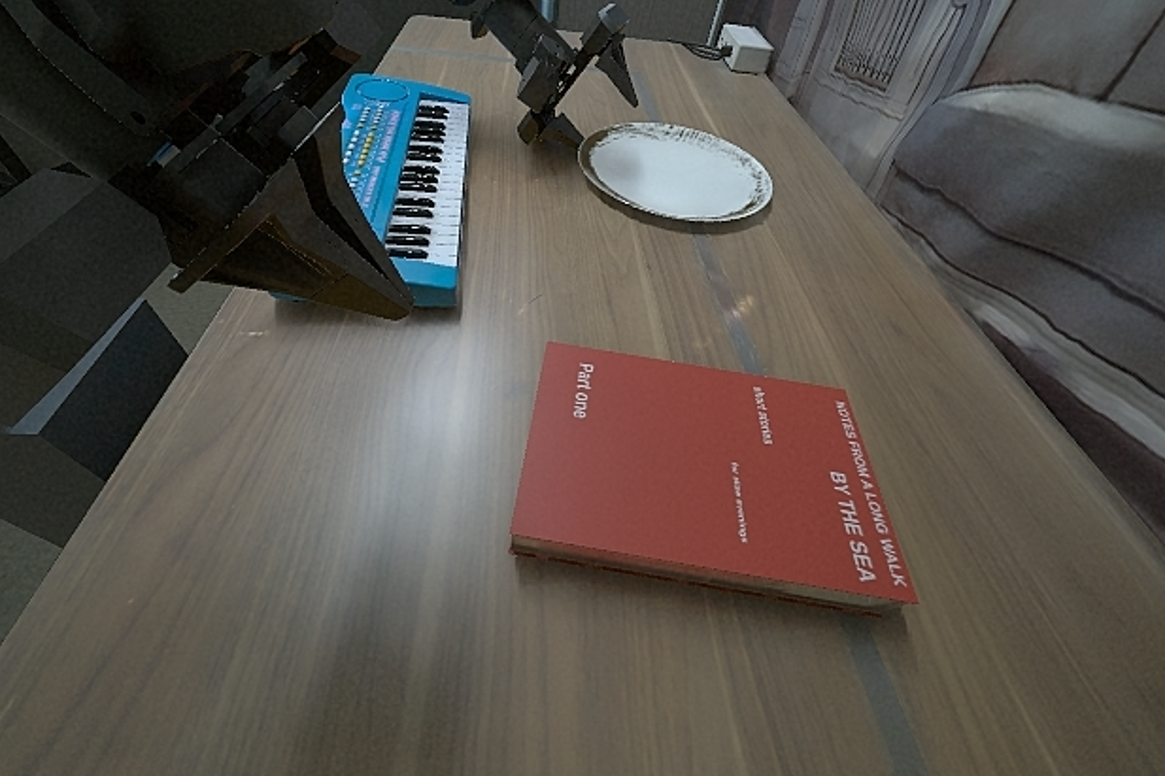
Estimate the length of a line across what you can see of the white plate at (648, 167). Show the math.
Physical span ~ 26.3 cm
Endpoints: (578, 152), (772, 191)
Apparent span = sqrt((772 - 578)**2 + (191 - 152)**2) = 198 px
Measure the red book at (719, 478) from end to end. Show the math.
Physical span ~ 23.8 cm
Endpoints: (527, 445), (885, 507)
Apparent span = sqrt((885 - 527)**2 + (507 - 445)**2) = 363 px
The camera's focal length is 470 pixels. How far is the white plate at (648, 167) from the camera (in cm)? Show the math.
Depth = focal length * physical span / apparent span = 470 * 26.3 / 198 = 62.4 cm
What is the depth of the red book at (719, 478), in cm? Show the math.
Depth = focal length * physical span / apparent span = 470 * 23.8 / 363 = 30.8 cm
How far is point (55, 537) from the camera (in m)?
0.47
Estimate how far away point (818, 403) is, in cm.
35.7
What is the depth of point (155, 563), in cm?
27.7
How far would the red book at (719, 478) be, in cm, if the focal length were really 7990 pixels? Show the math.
Depth = focal length * physical span / apparent span = 7990 * 23.8 / 363 = 523.9 cm
